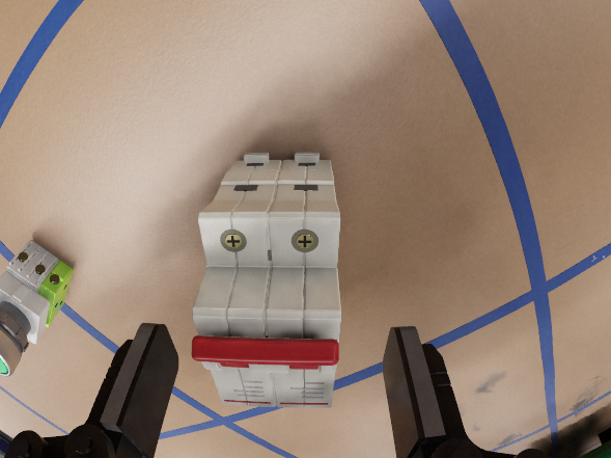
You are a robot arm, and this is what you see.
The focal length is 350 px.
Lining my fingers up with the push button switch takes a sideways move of 13 cm to the left.
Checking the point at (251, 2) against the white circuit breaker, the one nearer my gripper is the white circuit breaker.
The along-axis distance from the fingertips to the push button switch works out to 3 cm.
